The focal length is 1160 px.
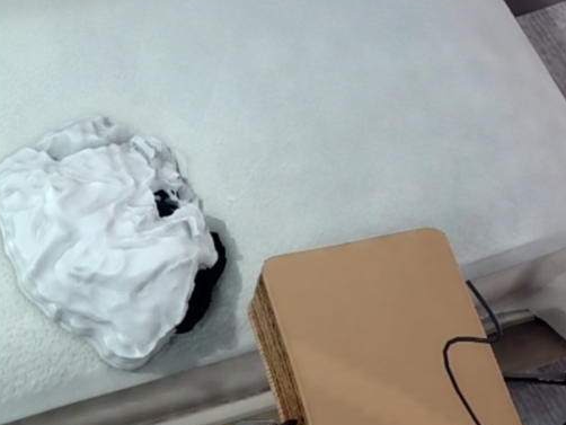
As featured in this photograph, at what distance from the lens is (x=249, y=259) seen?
1825 millimetres

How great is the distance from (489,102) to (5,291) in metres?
0.887

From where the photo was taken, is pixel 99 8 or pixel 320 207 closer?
pixel 320 207

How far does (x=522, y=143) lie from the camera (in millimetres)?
2001

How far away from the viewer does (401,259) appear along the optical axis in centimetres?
165.0

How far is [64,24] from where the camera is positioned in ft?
6.580

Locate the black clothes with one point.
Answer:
(202, 280)

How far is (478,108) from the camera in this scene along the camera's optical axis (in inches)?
79.33

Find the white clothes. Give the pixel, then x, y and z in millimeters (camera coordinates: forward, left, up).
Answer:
[63, 242], at (1677, 317, -44)

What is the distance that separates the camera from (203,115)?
6.346 feet

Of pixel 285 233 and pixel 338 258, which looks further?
pixel 285 233

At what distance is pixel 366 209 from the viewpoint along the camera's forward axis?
1.889 metres

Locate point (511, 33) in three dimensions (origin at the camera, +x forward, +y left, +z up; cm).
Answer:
(221.0, -43.5, 34.1)

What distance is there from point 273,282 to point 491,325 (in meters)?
0.581

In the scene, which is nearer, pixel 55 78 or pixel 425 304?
pixel 425 304

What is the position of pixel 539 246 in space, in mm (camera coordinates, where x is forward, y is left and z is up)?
(1953, -431, -57)

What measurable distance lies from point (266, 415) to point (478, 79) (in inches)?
27.33

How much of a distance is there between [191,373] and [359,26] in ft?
2.278

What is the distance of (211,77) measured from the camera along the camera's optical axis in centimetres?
197.7
